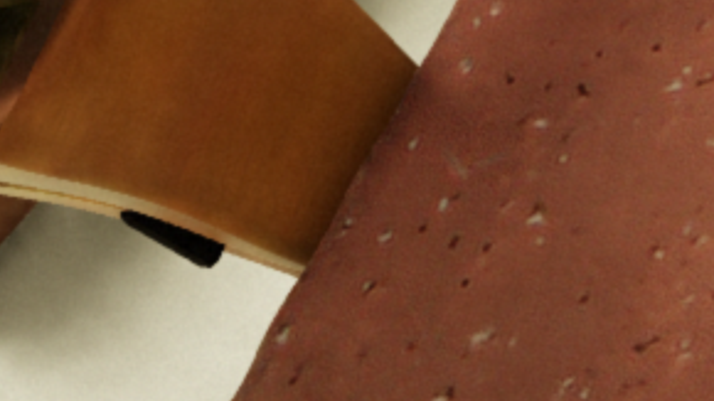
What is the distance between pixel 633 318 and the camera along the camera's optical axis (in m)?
0.55

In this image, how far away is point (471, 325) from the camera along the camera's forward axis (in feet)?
1.86

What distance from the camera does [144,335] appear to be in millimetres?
668

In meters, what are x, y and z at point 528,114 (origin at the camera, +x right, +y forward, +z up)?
(0.020, 0.581, 0.010)

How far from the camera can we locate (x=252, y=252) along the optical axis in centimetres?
59.2

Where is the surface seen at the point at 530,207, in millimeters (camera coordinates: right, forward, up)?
(20, 572, -1)

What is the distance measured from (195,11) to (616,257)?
57 mm

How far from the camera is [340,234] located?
1.922 ft

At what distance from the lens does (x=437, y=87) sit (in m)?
0.59

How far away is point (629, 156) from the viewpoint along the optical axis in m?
0.57

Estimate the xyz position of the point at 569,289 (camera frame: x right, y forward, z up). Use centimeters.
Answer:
(2.4, 56.1, -1.0)

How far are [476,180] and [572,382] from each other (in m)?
0.04

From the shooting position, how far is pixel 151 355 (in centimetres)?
66.5

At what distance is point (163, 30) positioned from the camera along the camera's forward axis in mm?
569
